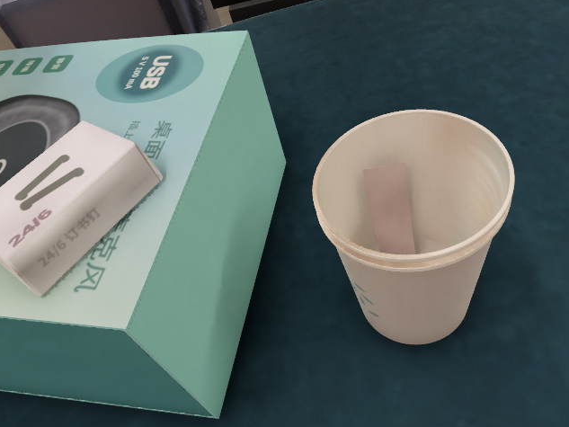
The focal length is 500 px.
1. Does the camera see the white cylindrical container at <455, 239> at a greater distance than the small white box at <89, 164>? (Y/N)
Y
2. Does the camera see the spot at pixel <137, 240> at a greater distance than the spot at pixel <224, 77>? (Y/N)
N
3. Does the camera see the spot at pixel <82, 330> at a greater distance than the spot at pixel <442, 209>? (Y/N)
N
4. Does the camera see the spot at pixel <189, 284> at a greater distance than the spot at pixel <508, 171>? (Y/N)
Y
5. Depth to the spot at pixel <128, 262>, please.
17.3cm
6. how far is it the white cylindrical container at <455, 239> to the small white box at <89, 164>
16.5cm
7. Say how far the spot at pixel <224, 77> is from the spot at pixel <128, 262>.
10.0cm
8. Next, the distance between the spot at pixel <82, 330> and the spot at pixel <137, 240>.
3.5cm
